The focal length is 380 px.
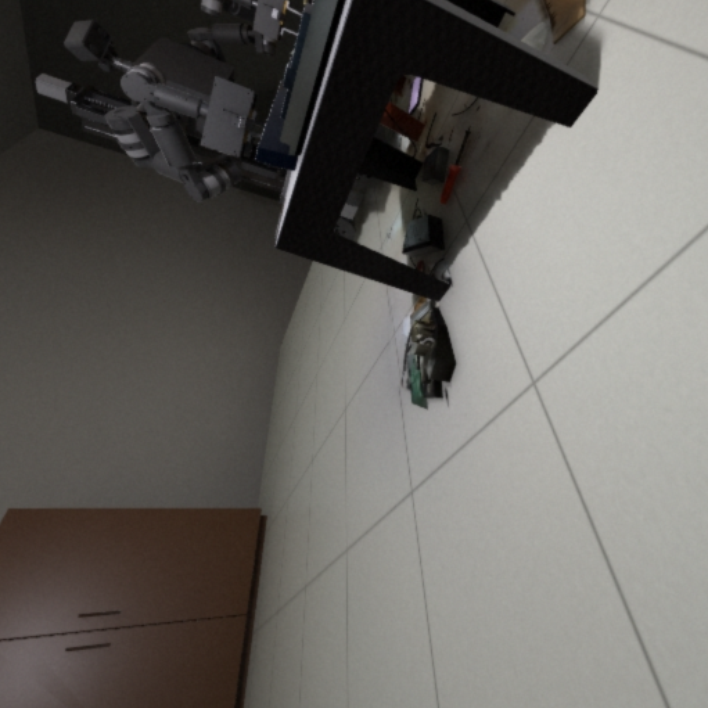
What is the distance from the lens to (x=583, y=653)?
0.419 metres

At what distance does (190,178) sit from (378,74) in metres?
0.717

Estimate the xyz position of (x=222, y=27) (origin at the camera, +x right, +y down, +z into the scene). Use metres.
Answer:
(-0.519, -1.324, 1.426)

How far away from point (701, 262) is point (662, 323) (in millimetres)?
69

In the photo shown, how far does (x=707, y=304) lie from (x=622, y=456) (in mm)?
176

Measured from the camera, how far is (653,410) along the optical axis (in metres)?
0.353

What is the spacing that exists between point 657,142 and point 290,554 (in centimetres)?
179.0

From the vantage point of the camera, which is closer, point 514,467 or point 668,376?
point 668,376

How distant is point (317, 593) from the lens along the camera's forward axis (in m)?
1.308

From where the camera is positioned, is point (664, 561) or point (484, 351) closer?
point (664, 561)

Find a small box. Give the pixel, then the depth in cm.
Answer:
(424, 233), 85.7 cm

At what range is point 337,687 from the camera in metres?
1.047

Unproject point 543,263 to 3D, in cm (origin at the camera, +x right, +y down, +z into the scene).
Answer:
(28.8, -13.8, 51.8)

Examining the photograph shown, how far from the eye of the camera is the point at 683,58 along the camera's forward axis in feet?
1.063

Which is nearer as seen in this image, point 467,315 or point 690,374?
point 690,374

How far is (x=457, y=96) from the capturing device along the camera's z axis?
34.72 inches

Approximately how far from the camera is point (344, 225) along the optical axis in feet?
5.077

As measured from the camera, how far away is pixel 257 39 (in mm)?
1397
